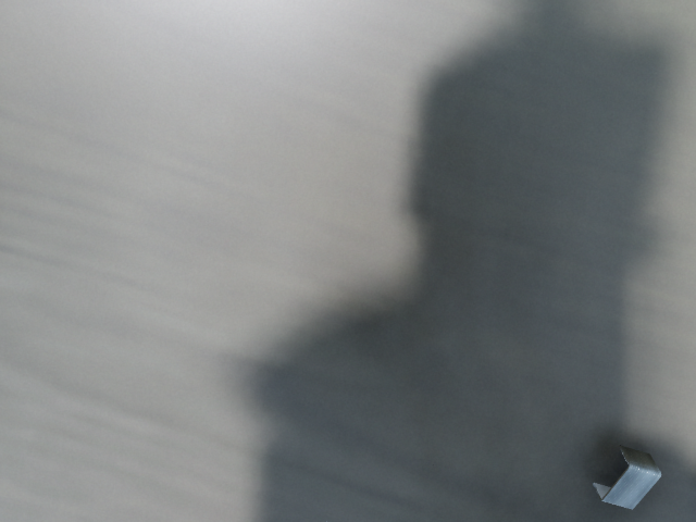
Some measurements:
Q1. Which has the larger depth value, point (139, 5) or the metallic u-shaped channel at pixel (630, 492)? Format: JSON
A1. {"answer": "metallic u-shaped channel at pixel (630, 492)"}

Q2. If I drew a straight line from the metallic u-shaped channel at pixel (630, 492) to point (631, 221), how long would it be? Answer in inches. Format: JSON
A2. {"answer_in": 2.4}

Q3. Measure the straight-line distance from point (132, 280) to point (4, 359). Answer in inches. Format: JSON
A3. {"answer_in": 1.4}

Q4. camera to point (132, 280) distance pls
Answer in inches. Format: JSON
A4. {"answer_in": 4.4}

Q5. How far off is point (4, 359) from whoever took this picture? Answer in inches. Format: JSON
A5. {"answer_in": 4.8}

Q6. What's the distance from my viewpoint to point (631, 221)? Answer in inches. Format: JSON
A6. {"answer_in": 4.1}

Q7. What's the z-distance of point (117, 325) from the camera? Answer in inches. Format: JSON
A7. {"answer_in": 4.6}

